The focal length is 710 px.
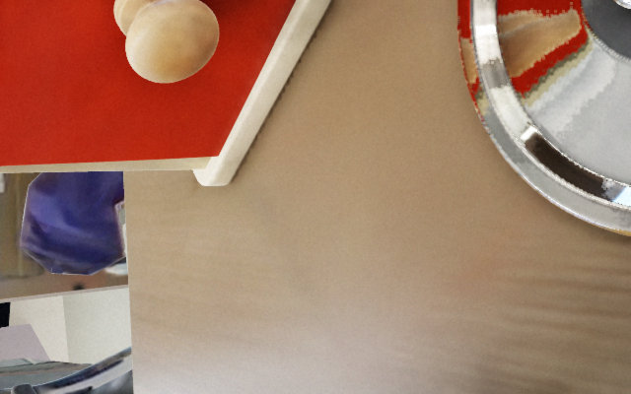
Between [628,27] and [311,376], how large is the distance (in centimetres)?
13.7

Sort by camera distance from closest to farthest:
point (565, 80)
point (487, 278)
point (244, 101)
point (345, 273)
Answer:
point (565, 80) < point (487, 278) < point (345, 273) < point (244, 101)

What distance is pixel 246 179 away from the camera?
24.4 centimetres

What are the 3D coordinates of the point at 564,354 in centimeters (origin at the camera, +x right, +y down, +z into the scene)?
(5.2, 3.3, 14.9)

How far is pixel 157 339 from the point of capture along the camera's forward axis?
304 millimetres

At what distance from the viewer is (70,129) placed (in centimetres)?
19.7

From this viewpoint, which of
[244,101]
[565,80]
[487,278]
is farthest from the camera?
[244,101]

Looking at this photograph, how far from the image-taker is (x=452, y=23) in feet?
0.557

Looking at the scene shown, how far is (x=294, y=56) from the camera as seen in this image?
0.703 feet

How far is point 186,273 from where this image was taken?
0.281 m

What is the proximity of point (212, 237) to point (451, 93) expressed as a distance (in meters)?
0.123

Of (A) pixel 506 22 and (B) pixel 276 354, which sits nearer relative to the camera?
(A) pixel 506 22

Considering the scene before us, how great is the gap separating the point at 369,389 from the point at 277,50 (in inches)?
3.97

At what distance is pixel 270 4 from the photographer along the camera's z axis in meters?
0.199

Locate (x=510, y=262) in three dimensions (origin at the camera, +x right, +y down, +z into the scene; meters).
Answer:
(0.043, 0.015, 0.159)

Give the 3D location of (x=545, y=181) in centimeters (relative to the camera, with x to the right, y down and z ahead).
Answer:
(4.7, -0.3, 14.6)

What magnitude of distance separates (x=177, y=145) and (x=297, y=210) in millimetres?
43

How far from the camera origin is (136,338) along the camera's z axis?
1.054 ft

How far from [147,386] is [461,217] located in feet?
0.647

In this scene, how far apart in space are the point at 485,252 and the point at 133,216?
196mm

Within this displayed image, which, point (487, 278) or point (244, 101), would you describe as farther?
point (244, 101)

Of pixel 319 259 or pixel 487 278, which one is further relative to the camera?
pixel 319 259

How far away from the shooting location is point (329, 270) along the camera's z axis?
210 millimetres
